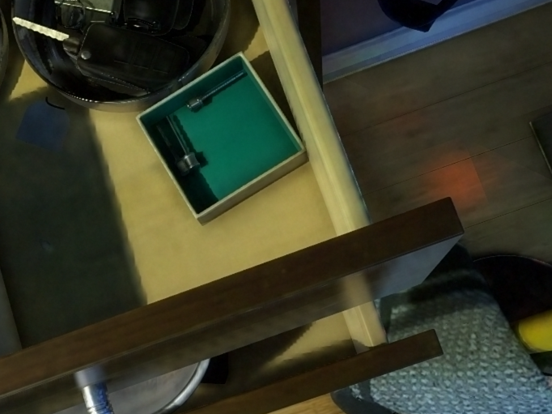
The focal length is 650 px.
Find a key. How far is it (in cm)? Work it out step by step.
Pixel: (150, 65)
Edges: (102, 80), (110, 25)
Size in the image = √((110 − 102)² + (80 − 25)²) = 56 px
True size ≈ 3.1 cm
Distance = focal length × true size ÷ size in the image = 650 × 3.1 ÷ 56 = 36.0 cm
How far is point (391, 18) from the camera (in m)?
0.979
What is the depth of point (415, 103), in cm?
138.6
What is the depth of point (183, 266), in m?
0.369
